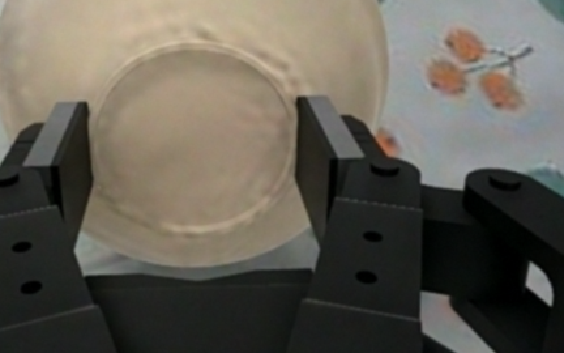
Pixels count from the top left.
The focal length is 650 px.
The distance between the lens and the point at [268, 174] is 162 millimetres.
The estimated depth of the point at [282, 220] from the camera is 176 millimetres.
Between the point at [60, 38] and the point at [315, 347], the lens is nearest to the point at [315, 347].
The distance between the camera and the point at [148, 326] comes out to 78 millimetres.
